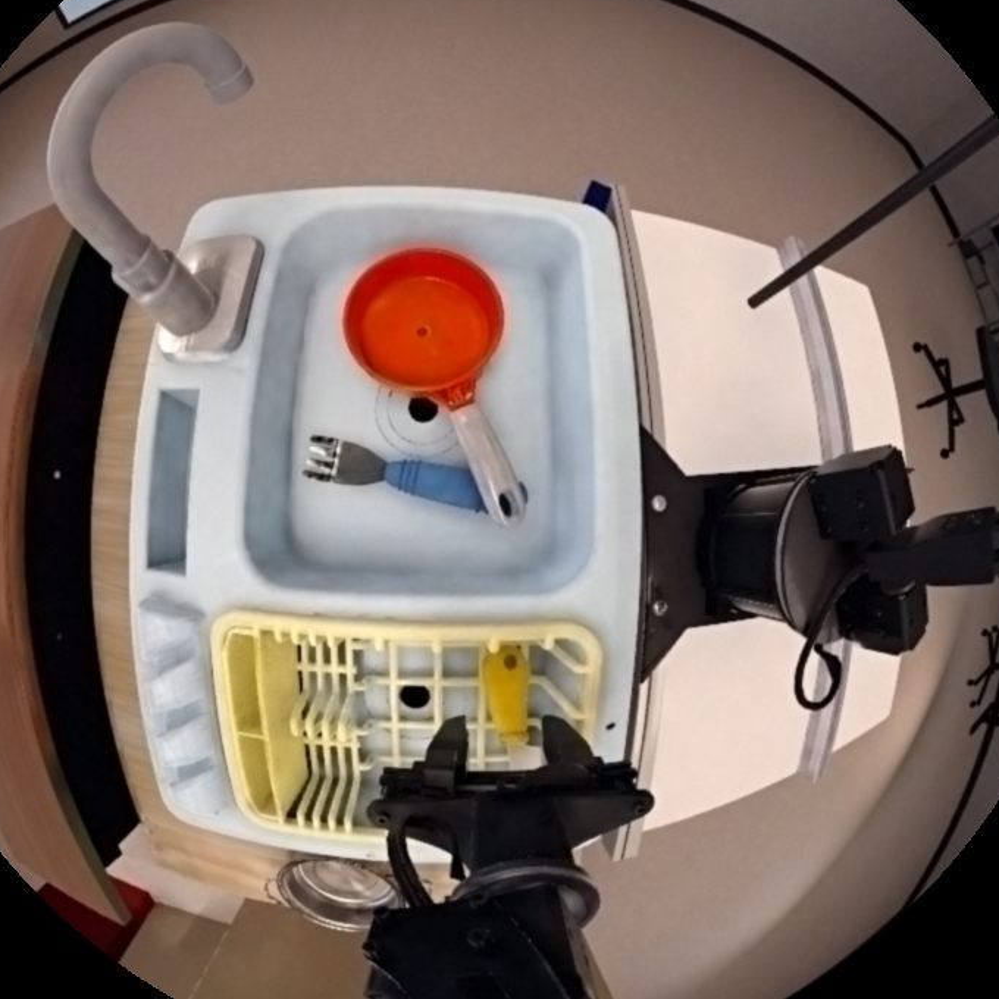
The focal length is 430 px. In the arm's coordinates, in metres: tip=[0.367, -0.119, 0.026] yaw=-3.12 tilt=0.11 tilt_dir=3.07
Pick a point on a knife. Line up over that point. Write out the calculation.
Knife: pixel (503, 700)
Going straight down, the gripper lands at: (498, 722)
Offset right in the image ≈ 0.003 m
Offset up in the image ≈ 0.011 m
Image right, in the arm's axes = (cos(yaw), sin(yaw)) = (cos(-3.12), sin(-3.12)) = (-1.000, -0.022)
Image up, in the arm's axes = (-sin(yaw), cos(yaw)) = (0.022, -1.000)
Move = offset right · image right + offset up · image up = 0.003 · (-1.000, -0.022) + 0.011 · (0.022, -1.000) = (-0.003, -0.011) m
Target = tip + move = (0.367, -0.119) + (-0.003, -0.011) = (0.364, -0.130) m
Distance to move = √((-0.003)² + (-0.011)²) = 0.011 m
Lined up before moving (within 0.02 m)? 0.011 < 0.02, so yes
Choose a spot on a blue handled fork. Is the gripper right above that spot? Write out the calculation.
Blue handled fork: pixel (460, 479)
Going straight down, the gripper lands at: (498, 722)
Offset right in the image ≈ -0.017 m
Offset up in the image ≈ 0.130 m
Image right, in the arm's axes = (cos(yaw), sin(yaw)) = (cos(-3.12), sin(-3.12)) = (-1.000, -0.022)
Image up, in the arm's axes = (-sin(yaw), cos(yaw)) = (0.022, -1.000)
Move = offset right · image right + offset up · image up = -0.017 · (-1.000, -0.022) + 0.130 · (0.022, -1.000) = (0.020, -0.130) m
Target = tip + move = (0.367, -0.119) + (0.020, -0.130) = (0.387, -0.249) m
Distance to move = √(0.020² + (-0.130)²) = 0.132 m
Lined up (within 0.02 m)? 0.132 ≥ 0.02, so no
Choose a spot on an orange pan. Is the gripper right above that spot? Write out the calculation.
Orange pan: pixel (440, 306)
Going straight down, the gripper lands at: (498, 722)
Offset right in the image ≈ -0.031 m
Offset up in the image ≈ 0.239 m
Image right, in the arm's axes = (cos(yaw), sin(yaw)) = (cos(-3.12), sin(-3.12)) = (-1.000, -0.022)
Image up, in the arm's axes = (-sin(yaw), cos(yaw)) = (0.022, -1.000)
Move = offset right · image right + offset up · image up = -0.031 · (-1.000, -0.022) + 0.239 · (0.022, -1.000) = (0.036, -0.238) m
Target = tip + move = (0.367, -0.119) + (0.036, -0.238) = (0.403, -0.357) m
Distance to move = √(0.036² + (-0.238)²) = 0.241 m
Lined up (within 0.02 m)? 0.241 ≥ 0.02, so no
